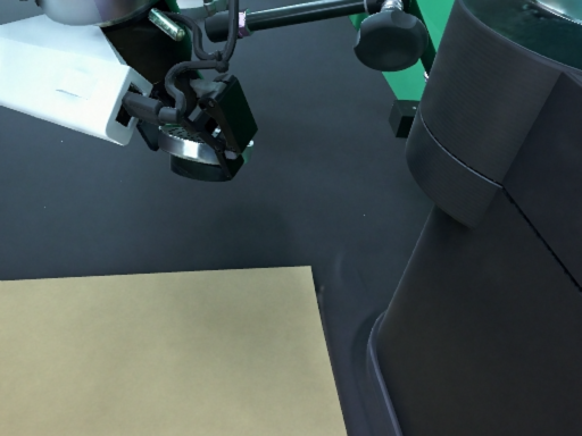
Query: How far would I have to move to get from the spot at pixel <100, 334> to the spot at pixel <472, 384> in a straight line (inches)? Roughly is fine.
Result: 12 in
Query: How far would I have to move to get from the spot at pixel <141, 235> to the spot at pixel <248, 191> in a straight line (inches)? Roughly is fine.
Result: 5 in
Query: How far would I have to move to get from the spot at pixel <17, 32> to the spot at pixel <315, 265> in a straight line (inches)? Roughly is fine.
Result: 13 in
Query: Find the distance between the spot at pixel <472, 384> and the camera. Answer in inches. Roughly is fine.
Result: 10 in
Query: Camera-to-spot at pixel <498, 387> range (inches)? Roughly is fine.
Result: 9 in
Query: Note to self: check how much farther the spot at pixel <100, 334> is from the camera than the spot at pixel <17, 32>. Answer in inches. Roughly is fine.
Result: 5 in
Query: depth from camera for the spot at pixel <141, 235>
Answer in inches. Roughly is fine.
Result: 19 in
